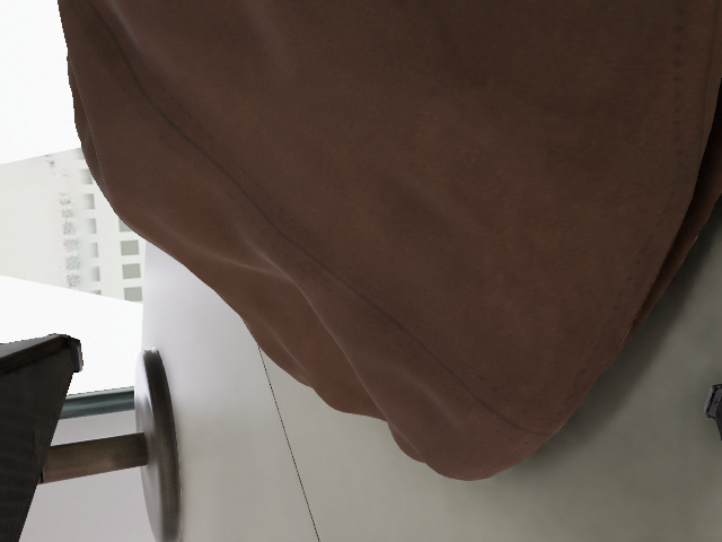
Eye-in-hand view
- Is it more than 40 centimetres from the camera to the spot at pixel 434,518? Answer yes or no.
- No
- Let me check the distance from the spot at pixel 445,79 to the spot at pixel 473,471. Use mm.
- About 74 millimetres, straight-line.
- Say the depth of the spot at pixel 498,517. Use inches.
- I'd say 6.5 inches.
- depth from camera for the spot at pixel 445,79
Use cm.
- Its depth is about 9.2 centimetres.
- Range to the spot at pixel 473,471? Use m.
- 0.136 metres, roughly.
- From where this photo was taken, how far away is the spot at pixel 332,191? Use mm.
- The spot at pixel 332,191 sits about 118 millimetres away.
